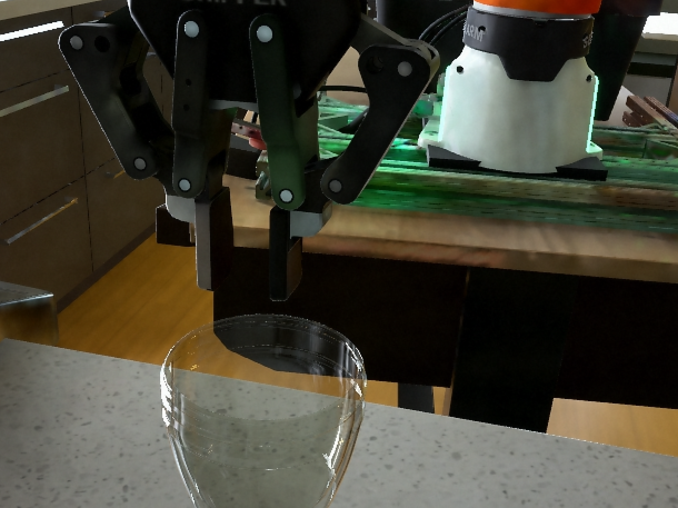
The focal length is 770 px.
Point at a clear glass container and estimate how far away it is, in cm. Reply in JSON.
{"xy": [295, 385], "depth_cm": 36.6}
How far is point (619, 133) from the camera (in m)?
0.900
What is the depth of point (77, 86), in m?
2.044
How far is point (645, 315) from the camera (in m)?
0.730
